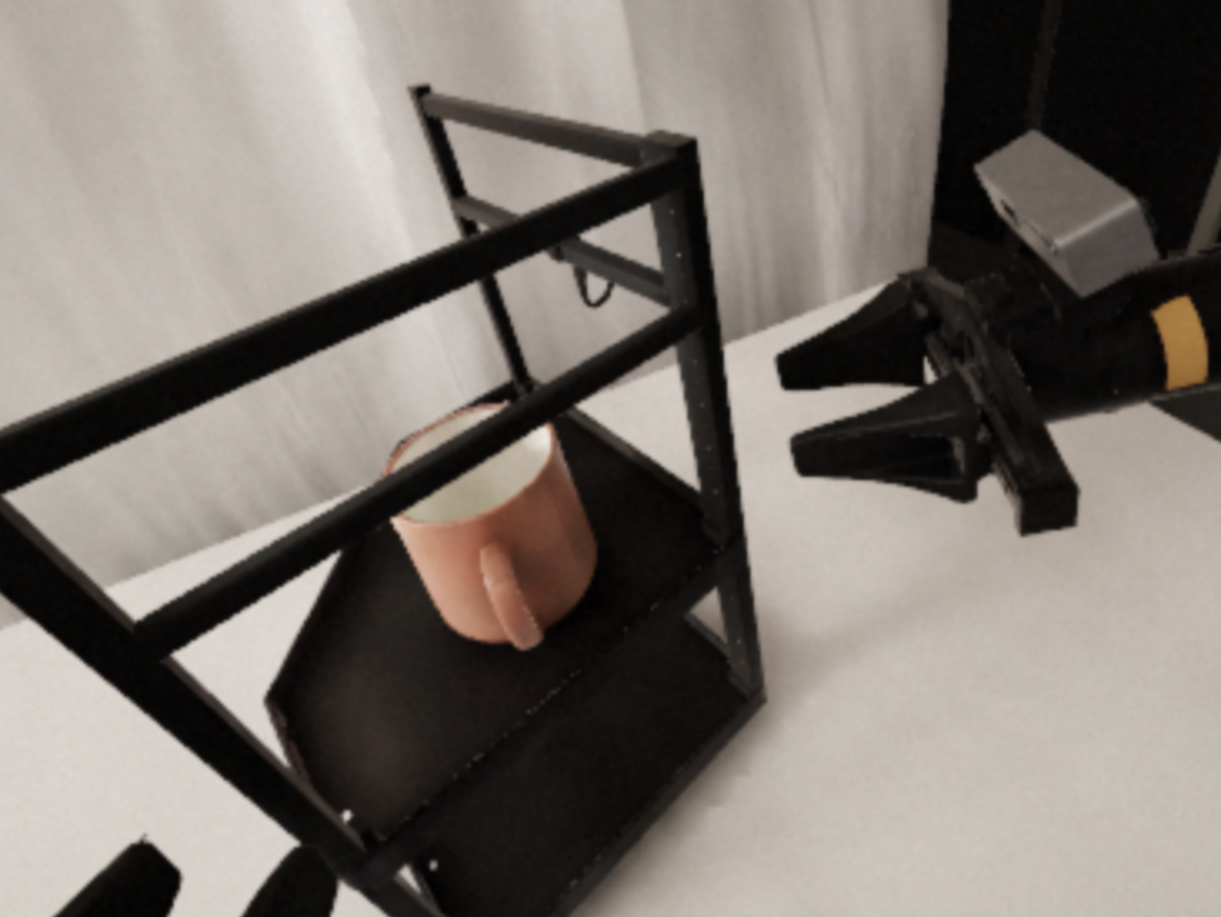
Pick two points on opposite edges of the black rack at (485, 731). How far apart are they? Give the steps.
True span ≈ 23.9 cm
Opposite edges: (183, 743), (691, 136)
Apparent span = sqrt((691 - 183)^2 + (743 - 136)^2) = 792 px
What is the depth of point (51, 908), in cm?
41.0
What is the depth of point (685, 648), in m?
0.485
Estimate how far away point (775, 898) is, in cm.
37.1
